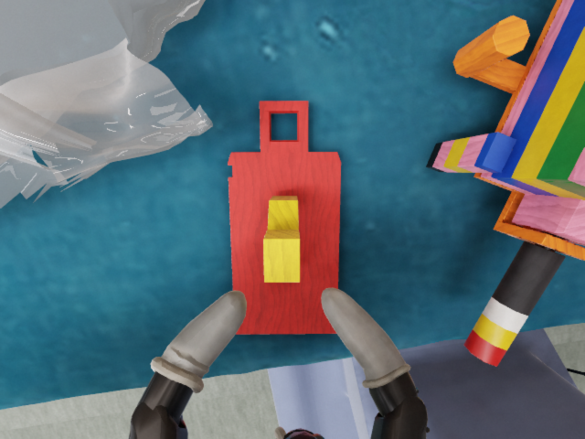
Operator: Give me the range from the camera to the red slab at x=293, y=245. [m]
Robot: 0.125 m
Operator: What's the straight distance from the red slab at x=293, y=245 over to point x=537, y=357, in m?
Robot: 0.442 m
Operator: Does the gap between the lens and point x=583, y=64 exceed 0.07 m? (Y/N)
Robot: Y
Operator: How far is point x=155, y=286 from where the picture was taken, in m?
Robot: 0.200 m
Operator: Let me know the depth of point x=537, y=357. [m]
Robot: 0.378 m
Operator: How far into the scene is point x=218, y=411, counting from the camera, in m?
Robot: 1.066 m
